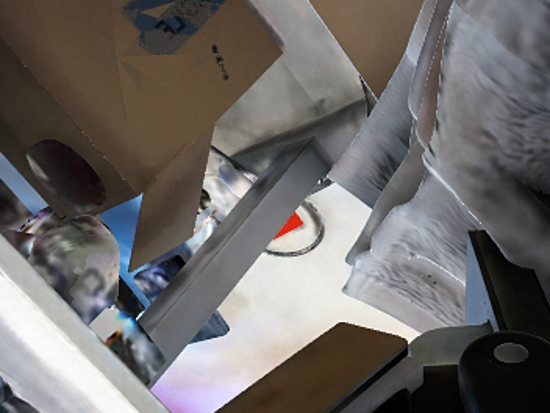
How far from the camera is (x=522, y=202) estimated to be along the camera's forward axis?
0.149 meters

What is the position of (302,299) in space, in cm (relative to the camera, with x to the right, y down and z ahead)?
(5.1, 17.2, 200.8)

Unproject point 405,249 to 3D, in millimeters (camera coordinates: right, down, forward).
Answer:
(25, 8, 207)

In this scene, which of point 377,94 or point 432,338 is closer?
point 432,338

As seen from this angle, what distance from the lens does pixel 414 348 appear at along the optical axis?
136mm

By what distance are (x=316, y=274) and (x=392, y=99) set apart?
173.1cm

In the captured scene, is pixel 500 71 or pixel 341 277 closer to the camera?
pixel 500 71

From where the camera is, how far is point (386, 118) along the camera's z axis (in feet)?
0.666

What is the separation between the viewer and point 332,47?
1506 millimetres

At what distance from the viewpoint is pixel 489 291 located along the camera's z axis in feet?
0.473

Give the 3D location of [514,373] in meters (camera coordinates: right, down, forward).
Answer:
(0.027, 0.018, 0.118)

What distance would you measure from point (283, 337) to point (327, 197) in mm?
489

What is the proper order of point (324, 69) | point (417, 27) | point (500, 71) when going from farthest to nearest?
point (324, 69) > point (417, 27) > point (500, 71)

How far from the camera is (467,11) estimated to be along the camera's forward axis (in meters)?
0.131

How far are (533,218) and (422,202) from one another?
0.031 meters

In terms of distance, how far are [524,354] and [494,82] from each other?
3.7 cm

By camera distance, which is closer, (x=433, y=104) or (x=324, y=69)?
(x=433, y=104)

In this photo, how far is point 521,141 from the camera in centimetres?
14.6

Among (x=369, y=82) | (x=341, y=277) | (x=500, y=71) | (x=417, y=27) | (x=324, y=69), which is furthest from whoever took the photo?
(x=341, y=277)

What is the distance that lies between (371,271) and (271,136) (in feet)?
4.945

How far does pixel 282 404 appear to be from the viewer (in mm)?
108

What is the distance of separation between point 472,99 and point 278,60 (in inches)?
57.50

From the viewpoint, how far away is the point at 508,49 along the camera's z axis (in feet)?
0.422
